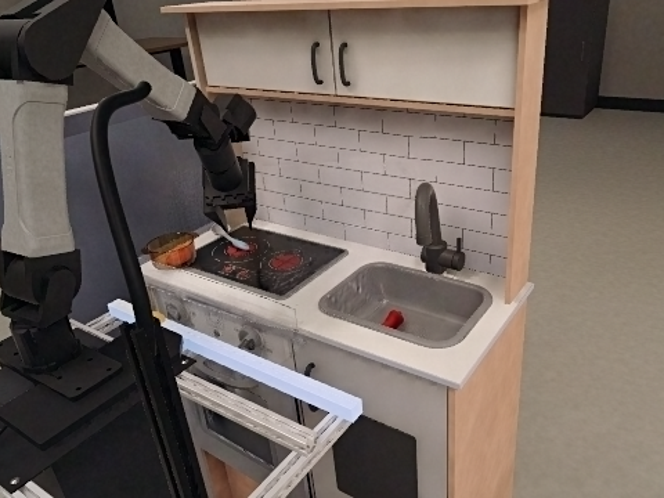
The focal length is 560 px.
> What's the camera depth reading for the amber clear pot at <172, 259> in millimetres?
1022
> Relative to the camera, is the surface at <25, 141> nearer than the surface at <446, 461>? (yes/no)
yes
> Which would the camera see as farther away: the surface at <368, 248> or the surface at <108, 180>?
surface at <368, 248>
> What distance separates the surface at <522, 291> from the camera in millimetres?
867
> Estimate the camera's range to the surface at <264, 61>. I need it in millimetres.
948
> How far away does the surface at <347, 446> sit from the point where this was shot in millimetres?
897
